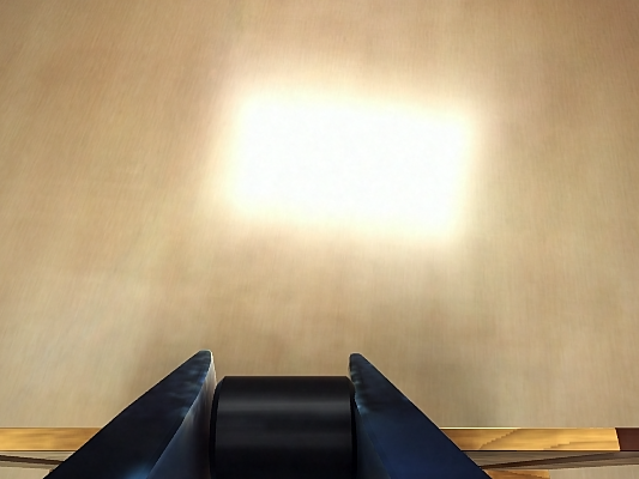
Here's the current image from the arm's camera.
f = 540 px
Query: Compare the point at (28, 282) with the point at (288, 107): which one is closer to the camera?
Options: the point at (288, 107) | the point at (28, 282)
Result: the point at (28, 282)
Query: Who's closer to the camera, the point at (155, 361) or the point at (429, 55)?
Options: the point at (429, 55) | the point at (155, 361)
Result: the point at (155, 361)
Query: How far apart are the point at (419, 195) and the point at (164, 230) in real space, point to point?
Options: 302 mm | 164 mm
Result: 164 mm
